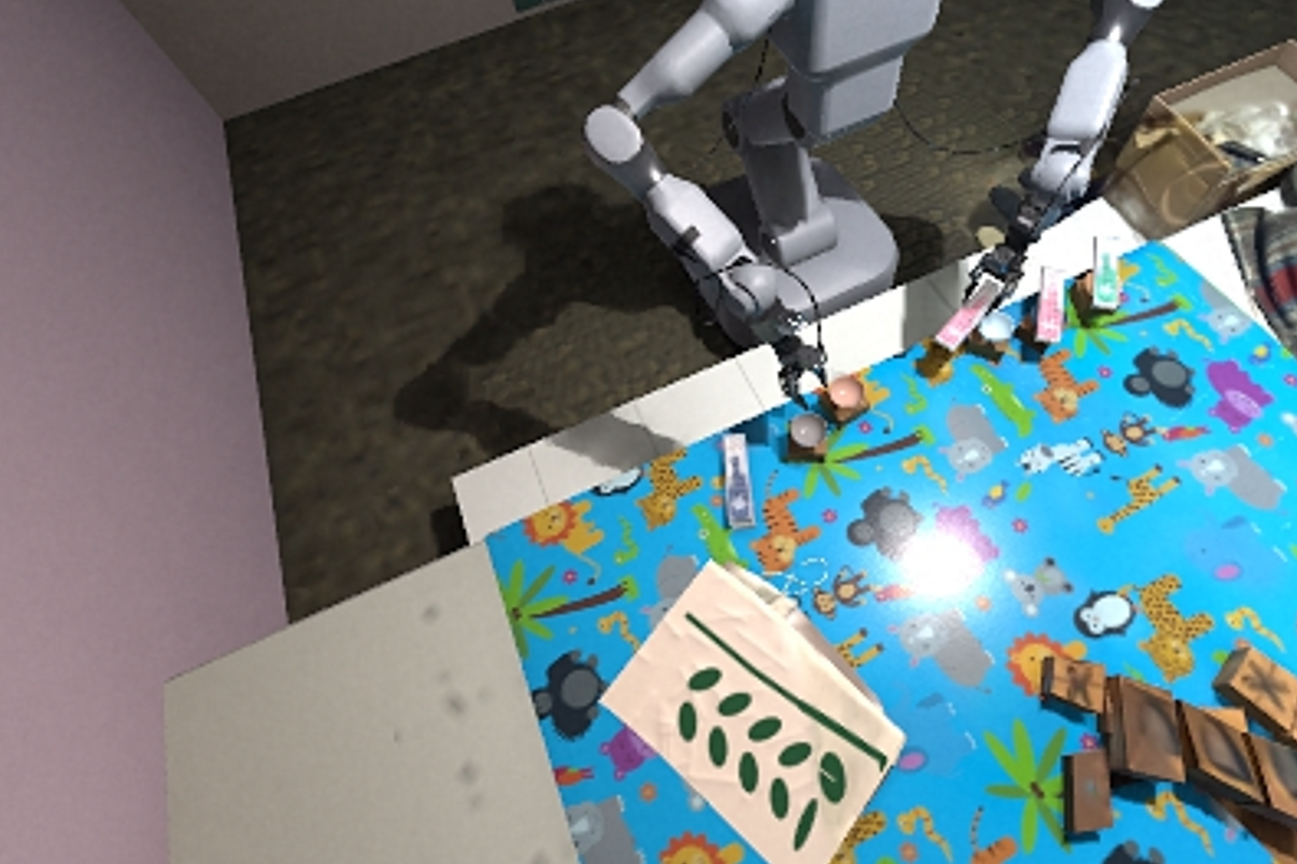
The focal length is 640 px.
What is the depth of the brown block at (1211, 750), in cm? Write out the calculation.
True size: about 15.5 cm
Edges: (1197, 706), (1228, 801)
Size in the image = sqrt((1228 - 1197)^2 + (801 - 706)^2) = 100 px
Depth = focal length * true size / size in the image = 640 * 15.5 / 100 = 99.2 cm
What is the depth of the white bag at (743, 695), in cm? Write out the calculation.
True size: about 45.5 cm
Edges: (663, 619), (863, 809)
Size in the image = sqrt((863 - 663)^2 + (809 - 619)^2) = 276 px
Depth = focal length * true size / size in the image = 640 * 45.5 / 276 = 105.5 cm
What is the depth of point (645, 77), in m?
1.09
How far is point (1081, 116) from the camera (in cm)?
119.8
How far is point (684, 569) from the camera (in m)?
1.33
